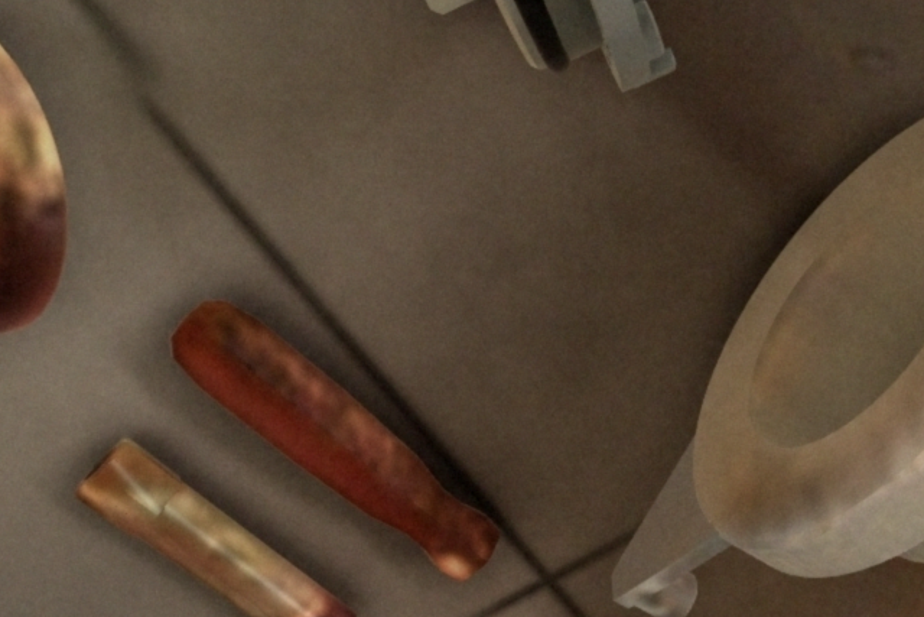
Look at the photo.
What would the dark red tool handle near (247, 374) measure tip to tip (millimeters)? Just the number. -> 84
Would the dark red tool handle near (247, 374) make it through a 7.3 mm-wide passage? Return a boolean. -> false
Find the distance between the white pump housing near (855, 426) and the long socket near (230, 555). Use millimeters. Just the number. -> 148
